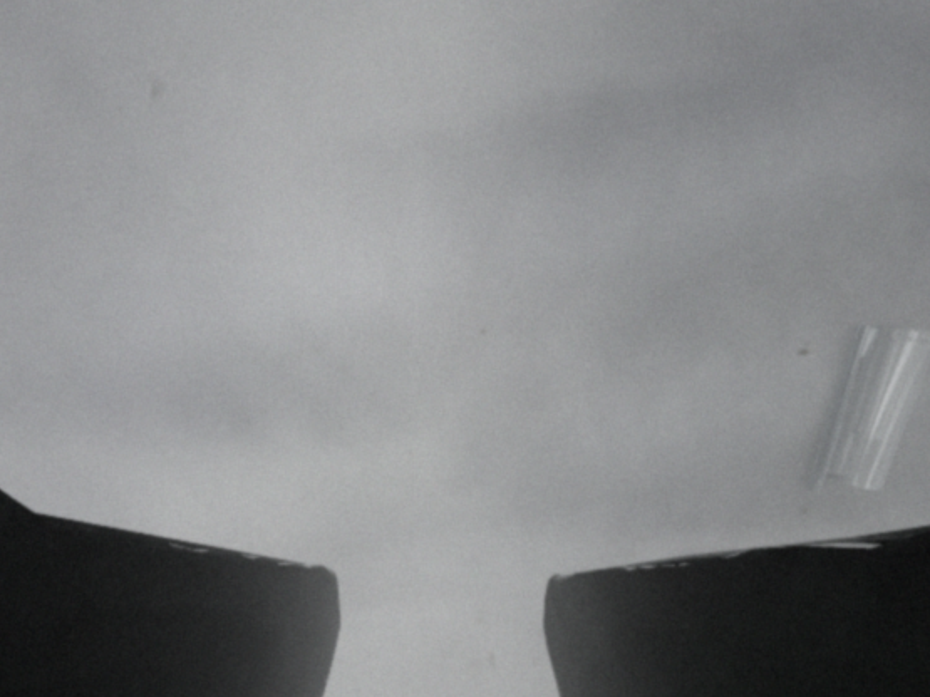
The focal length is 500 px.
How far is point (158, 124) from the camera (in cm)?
11.5
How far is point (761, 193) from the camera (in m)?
0.12
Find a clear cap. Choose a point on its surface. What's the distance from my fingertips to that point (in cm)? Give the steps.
Where the fingertips would meet: pixel (438, 555), depth ≈ 7.6 cm
Clear cap: pixel (853, 464), depth ≈ 12.6 cm
Ahead = object depth − fingertip depth = 12.6 − 7.6 = 5.0 cm
Right of the fingertips ≈ 10.4 cm
Down from the fingertips ≈ -0.9 cm
Total distance = √(ahead² + right² + down²) = √(5.0² + 10.4² + (-0.9)²) = 11.6 cm
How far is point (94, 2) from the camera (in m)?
0.11
